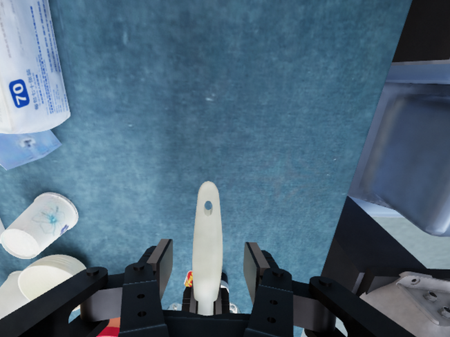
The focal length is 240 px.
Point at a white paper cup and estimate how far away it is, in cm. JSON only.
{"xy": [36, 225], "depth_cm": 33.8}
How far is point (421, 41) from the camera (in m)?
0.333
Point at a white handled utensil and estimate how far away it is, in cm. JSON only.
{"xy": [202, 250], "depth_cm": 17.6}
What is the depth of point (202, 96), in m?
0.320
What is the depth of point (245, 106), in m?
0.324
